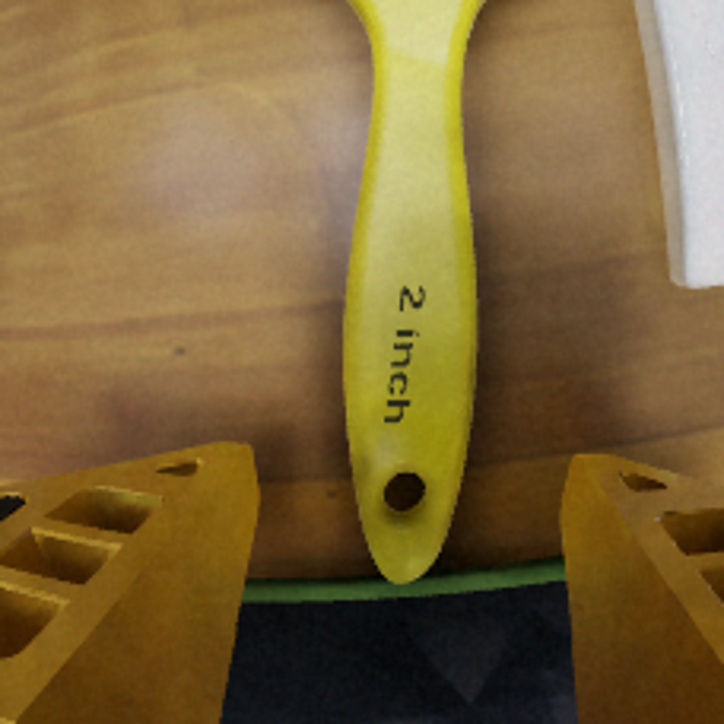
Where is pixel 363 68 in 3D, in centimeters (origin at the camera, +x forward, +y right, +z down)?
(11.0, 0.0, -5.3)

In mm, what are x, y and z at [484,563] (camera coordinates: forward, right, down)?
(124, 24, 40)

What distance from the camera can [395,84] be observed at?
3.92 inches

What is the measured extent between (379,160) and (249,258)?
0.03m

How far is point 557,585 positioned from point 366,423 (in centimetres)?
5.1

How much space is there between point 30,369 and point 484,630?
0.349ft

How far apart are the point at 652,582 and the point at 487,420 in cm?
6.1

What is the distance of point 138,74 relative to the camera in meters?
0.11

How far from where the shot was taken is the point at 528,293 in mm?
115

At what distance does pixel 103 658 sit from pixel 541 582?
3.60 inches

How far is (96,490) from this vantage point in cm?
7.6

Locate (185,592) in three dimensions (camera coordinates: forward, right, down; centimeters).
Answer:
(7.1, -2.0, 2.7)

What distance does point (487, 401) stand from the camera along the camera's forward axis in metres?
0.12

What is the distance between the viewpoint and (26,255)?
12.2 centimetres

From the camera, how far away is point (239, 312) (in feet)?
0.39

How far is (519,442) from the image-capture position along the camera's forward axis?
4.71 inches

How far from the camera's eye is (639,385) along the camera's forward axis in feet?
0.38
